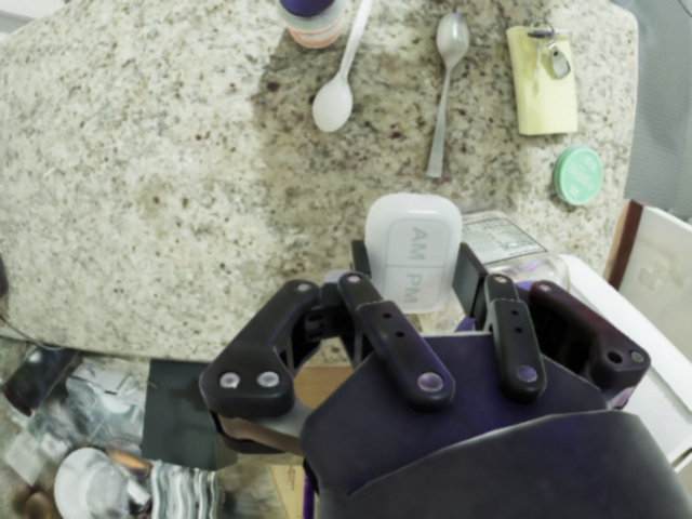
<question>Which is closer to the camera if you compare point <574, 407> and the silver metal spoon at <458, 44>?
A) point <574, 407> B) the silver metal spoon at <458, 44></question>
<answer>A)</answer>
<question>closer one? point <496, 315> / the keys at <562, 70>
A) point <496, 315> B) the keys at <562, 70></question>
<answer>A)</answer>
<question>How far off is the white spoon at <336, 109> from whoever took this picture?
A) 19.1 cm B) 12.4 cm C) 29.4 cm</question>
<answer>C)</answer>
